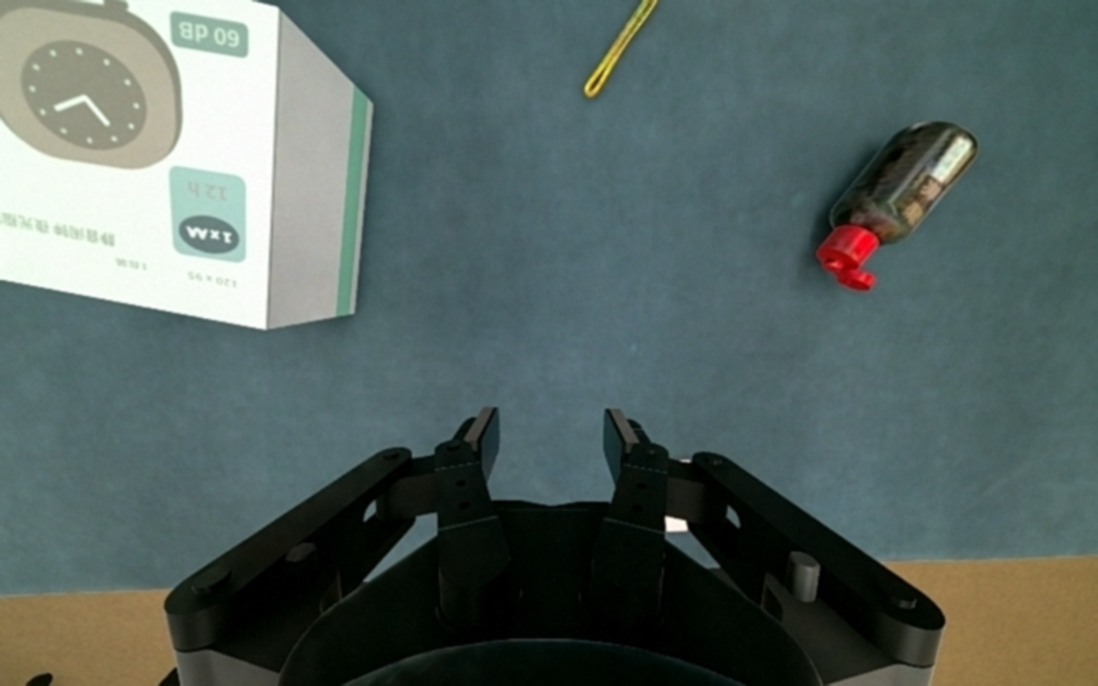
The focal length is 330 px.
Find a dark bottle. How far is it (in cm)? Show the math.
Position in the image: (878, 212)
Opposite edges: (862, 172), (921, 220)
Size in the image = sqrt((921 - 862)^2 + (220 - 172)^2) = 76 px
True size: about 5.1 cm
Depth = focal length * true size / size in the image = 330 * 5.1 / 76 = 22.1 cm
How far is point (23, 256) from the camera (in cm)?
18.2
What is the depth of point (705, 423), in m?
0.302
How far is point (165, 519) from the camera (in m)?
0.316
